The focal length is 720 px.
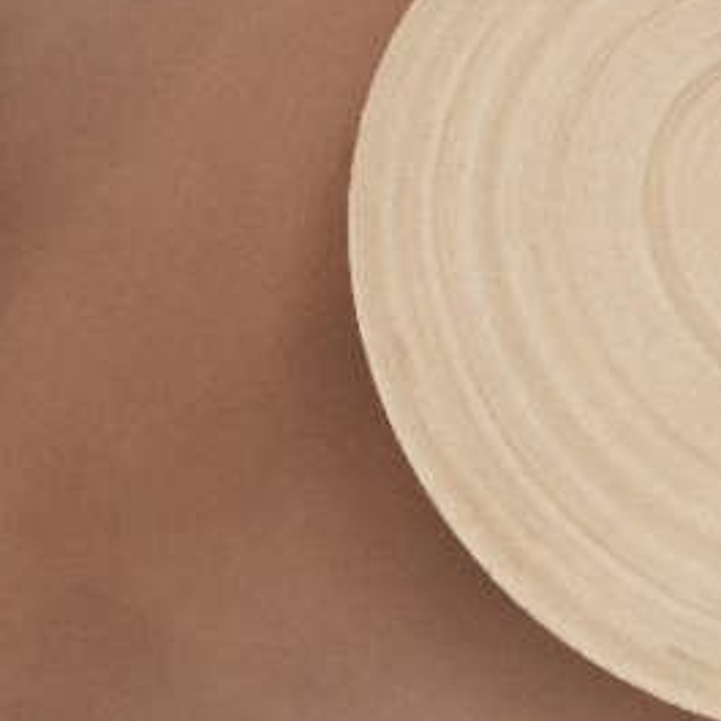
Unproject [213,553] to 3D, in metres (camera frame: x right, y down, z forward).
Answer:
(-0.050, 0.063, 0.232)

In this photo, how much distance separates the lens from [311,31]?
0.872ft

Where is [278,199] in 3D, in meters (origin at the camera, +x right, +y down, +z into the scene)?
(-0.030, -0.056, 0.252)

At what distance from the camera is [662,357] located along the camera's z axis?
187mm

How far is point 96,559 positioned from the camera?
0.245m

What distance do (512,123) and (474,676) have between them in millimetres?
166

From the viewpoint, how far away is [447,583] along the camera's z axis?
0.685 feet

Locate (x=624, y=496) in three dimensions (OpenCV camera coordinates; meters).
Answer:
(0.066, 0.035, 0.173)

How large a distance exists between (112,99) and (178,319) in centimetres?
11.0

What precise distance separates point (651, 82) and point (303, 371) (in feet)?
0.478

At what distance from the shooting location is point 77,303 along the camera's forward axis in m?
0.269

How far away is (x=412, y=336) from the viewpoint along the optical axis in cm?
18.5

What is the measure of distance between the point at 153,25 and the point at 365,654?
0.872 feet

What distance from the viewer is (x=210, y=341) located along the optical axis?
0.813 feet

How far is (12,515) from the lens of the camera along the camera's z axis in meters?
0.260

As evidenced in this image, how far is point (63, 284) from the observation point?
27.3cm
